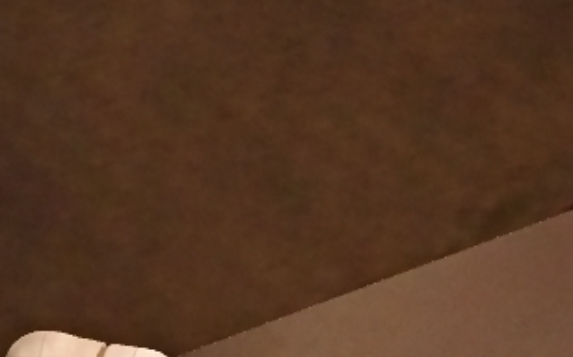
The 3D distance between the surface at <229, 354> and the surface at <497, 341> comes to 0.22 m.
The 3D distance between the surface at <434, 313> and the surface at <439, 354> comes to 0.05 m.
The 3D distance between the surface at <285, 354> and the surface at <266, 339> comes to 0.02 m.
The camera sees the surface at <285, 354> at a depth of 3.12 m.
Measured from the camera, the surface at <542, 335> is 3.14 m away.
